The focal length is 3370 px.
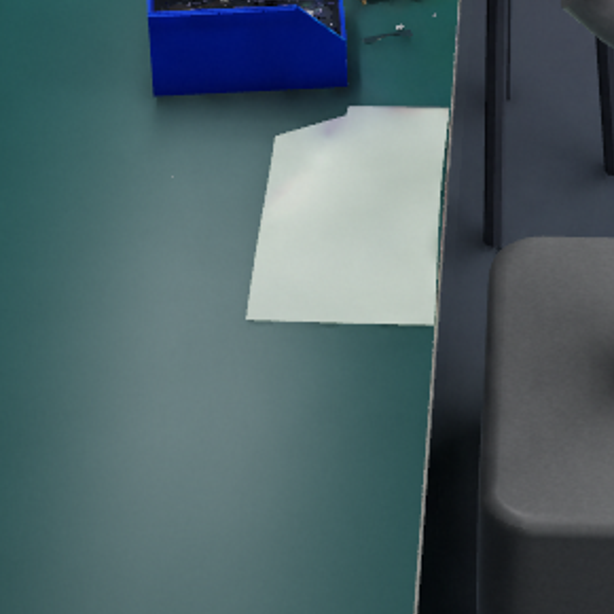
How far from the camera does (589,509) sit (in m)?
3.50

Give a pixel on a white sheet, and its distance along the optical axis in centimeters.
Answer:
(350,223), 296.2 centimeters

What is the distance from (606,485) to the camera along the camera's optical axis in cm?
352.0

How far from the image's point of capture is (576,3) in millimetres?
2753

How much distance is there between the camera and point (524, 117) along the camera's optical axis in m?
4.41

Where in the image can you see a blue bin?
(265, 37)

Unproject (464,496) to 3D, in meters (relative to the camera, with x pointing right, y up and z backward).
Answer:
(0.181, -0.218, -3.877)

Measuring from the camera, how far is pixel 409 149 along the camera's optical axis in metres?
3.04

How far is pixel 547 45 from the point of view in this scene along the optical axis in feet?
14.85

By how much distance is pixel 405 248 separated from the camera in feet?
9.62

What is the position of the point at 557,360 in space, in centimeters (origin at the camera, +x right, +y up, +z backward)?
(27.3, -5.9, -367.0)

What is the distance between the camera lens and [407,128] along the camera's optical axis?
3.06 meters
